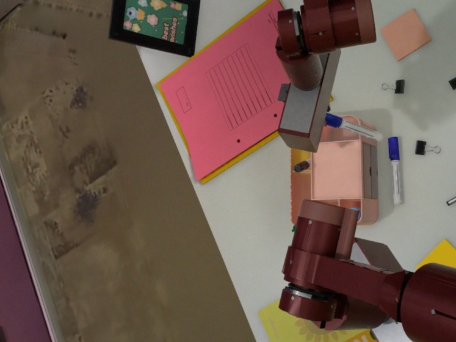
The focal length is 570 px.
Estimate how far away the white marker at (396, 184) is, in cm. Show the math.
Real size ~ 8.2 cm
Edges: (395, 160), (397, 204)
Apparent size = sqrt((397 - 395)**2 + (204 - 160)**2) = 44 px
Depth = focal length * real size / apparent size = 570 * 8.2 / 44 = 106.2 cm
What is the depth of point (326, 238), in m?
0.50
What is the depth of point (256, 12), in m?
1.22
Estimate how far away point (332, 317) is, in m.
0.51
